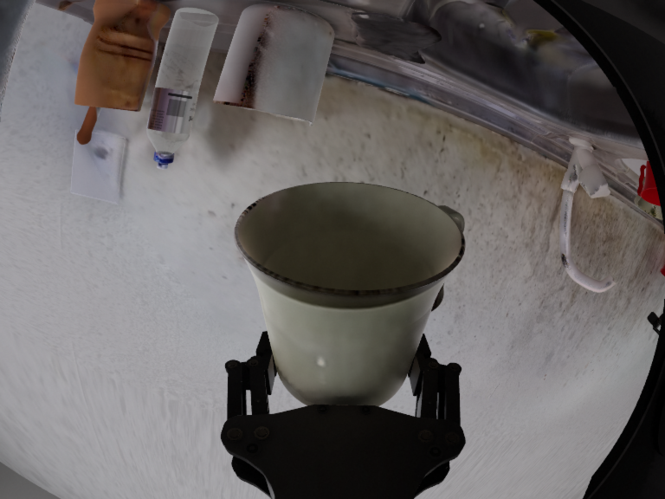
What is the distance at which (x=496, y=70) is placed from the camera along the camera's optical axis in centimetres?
38.6

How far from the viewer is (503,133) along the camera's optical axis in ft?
1.574

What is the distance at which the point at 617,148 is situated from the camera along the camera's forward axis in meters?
0.343

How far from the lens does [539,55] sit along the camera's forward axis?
0.363 meters

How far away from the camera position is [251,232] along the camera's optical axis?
5.18 inches

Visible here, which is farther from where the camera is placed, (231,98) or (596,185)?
(596,185)

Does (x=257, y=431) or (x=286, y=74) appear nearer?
(x=257, y=431)

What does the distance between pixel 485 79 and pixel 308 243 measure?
0.397 m

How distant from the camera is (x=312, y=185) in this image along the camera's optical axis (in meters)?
0.160

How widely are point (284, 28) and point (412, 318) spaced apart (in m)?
0.326

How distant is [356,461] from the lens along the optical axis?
0.318 feet

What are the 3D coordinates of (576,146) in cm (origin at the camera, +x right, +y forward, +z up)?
(39.6, 42.3, 16.7)

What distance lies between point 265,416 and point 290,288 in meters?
0.057

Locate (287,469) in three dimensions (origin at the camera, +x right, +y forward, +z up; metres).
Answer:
(-0.015, 0.093, -0.073)

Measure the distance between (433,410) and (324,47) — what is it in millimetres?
365

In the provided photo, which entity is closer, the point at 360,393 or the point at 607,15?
the point at 607,15

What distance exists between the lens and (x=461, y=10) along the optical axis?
0.339m
